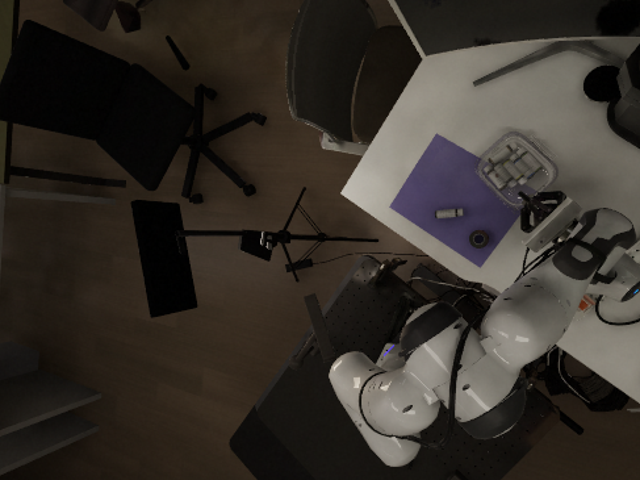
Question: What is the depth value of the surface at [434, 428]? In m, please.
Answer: Approx. 1.29 m

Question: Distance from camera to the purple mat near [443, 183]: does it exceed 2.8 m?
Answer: No

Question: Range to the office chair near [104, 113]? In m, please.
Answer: Approx. 2.16 m

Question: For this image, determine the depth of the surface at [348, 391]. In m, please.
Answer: Approx. 0.90 m

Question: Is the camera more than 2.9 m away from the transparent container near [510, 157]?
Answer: No

